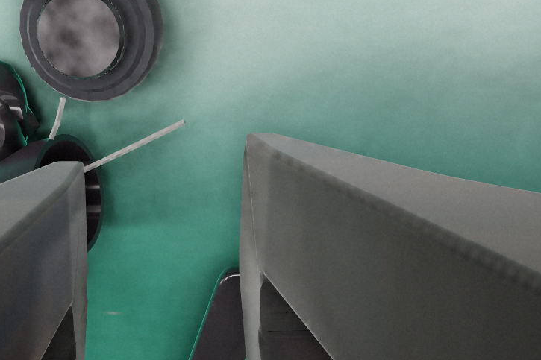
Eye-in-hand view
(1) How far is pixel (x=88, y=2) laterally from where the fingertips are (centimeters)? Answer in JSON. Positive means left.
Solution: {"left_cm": 0.8}
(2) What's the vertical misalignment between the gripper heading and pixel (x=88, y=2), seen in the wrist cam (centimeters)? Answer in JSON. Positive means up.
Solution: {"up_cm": 1.5}
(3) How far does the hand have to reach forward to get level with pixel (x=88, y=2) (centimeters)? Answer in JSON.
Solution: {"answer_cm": 1.7}
